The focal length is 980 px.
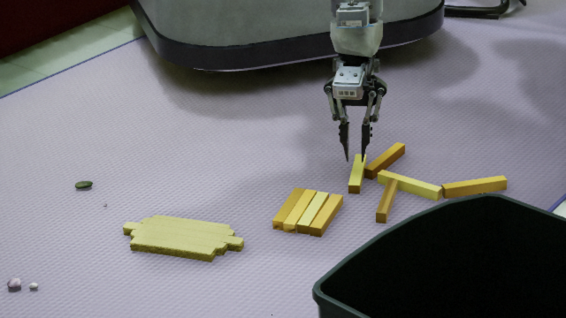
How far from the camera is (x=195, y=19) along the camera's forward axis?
1.751m

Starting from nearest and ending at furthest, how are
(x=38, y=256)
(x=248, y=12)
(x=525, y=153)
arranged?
(x=38, y=256) → (x=525, y=153) → (x=248, y=12)

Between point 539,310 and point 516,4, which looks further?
point 516,4

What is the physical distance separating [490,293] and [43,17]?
4.666 feet

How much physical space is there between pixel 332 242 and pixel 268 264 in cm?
10.1

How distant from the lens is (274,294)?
49.34 inches

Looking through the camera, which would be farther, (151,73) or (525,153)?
(151,73)

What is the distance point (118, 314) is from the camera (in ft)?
4.030

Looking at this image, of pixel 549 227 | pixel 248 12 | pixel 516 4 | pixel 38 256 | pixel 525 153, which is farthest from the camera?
pixel 516 4

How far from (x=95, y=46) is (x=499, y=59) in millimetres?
844

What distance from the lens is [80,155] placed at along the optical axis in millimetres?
1628

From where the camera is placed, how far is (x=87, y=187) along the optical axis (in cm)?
152.0

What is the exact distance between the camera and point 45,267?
133.2 cm

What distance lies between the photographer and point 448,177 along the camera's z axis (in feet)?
4.951

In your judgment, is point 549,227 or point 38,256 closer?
point 549,227

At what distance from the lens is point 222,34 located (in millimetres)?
1752

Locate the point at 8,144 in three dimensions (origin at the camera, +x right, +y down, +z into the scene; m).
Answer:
(-0.470, -0.025, 1.675)

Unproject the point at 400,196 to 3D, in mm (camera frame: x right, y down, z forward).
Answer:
(175, 56, 1462)

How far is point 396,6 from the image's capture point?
1.824m

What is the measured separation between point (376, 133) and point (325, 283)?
2.983ft

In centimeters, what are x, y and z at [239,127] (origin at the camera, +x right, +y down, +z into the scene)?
(-7.6, -5.4, 169.6)

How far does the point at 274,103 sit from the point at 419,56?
35.1 cm

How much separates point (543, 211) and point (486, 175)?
0.676 metres
